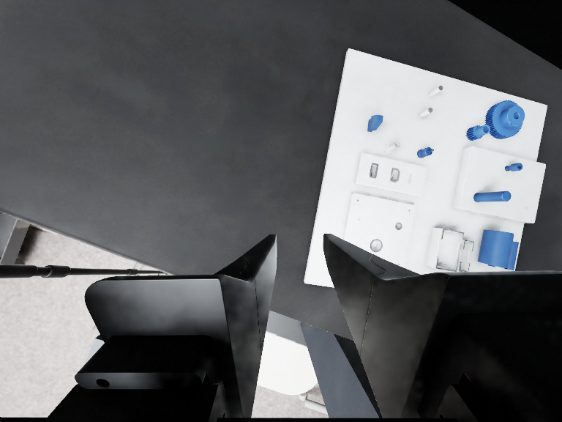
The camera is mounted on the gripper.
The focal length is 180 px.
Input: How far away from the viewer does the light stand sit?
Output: 0.38 metres
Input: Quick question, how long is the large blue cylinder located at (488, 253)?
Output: 0.06 metres
